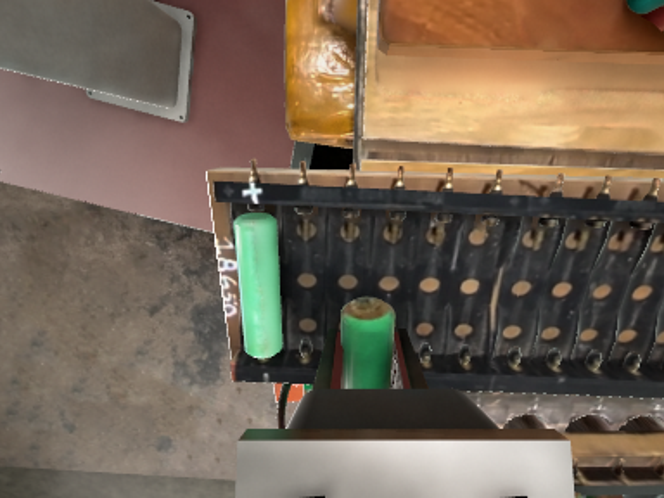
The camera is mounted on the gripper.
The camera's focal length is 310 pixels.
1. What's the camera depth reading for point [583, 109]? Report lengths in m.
About 0.165 meters
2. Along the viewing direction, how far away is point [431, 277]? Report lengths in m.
About 0.149 meters
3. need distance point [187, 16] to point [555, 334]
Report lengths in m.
About 0.684 meters
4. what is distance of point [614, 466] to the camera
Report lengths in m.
About 0.170 meters
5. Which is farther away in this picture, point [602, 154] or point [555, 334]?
Point [602, 154]
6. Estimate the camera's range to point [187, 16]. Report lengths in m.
About 0.538 meters
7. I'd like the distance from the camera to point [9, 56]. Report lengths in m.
About 0.317 meters
